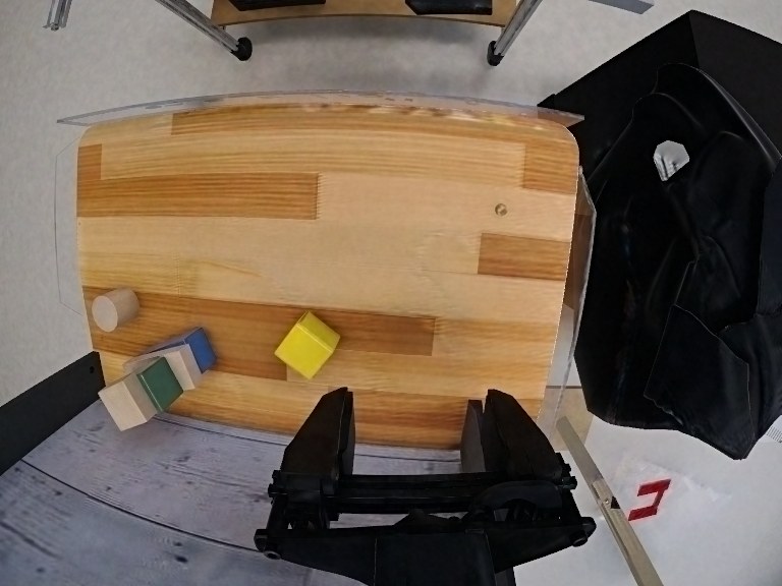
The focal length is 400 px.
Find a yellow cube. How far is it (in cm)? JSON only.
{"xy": [308, 355], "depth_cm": 25.3}
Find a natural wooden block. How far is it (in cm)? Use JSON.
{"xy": [132, 407], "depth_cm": 20.4}
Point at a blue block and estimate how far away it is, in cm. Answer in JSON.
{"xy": [197, 346], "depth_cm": 26.7}
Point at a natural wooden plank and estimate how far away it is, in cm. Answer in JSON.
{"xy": [182, 358], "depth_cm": 24.4}
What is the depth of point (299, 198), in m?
0.26
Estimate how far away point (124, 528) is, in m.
0.17
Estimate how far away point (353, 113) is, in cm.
24.3
